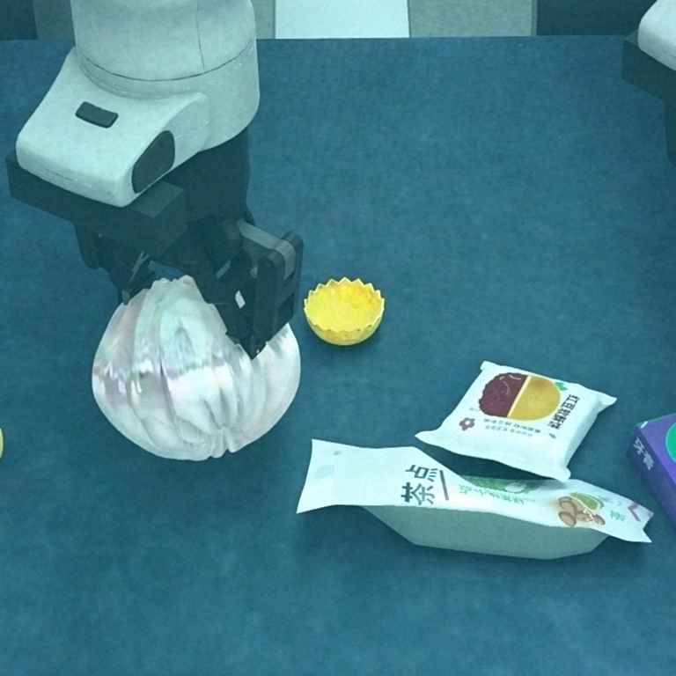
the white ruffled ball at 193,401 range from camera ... 1.3 m.
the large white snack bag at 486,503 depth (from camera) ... 1.3 m.
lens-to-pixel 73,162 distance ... 1.2 m.
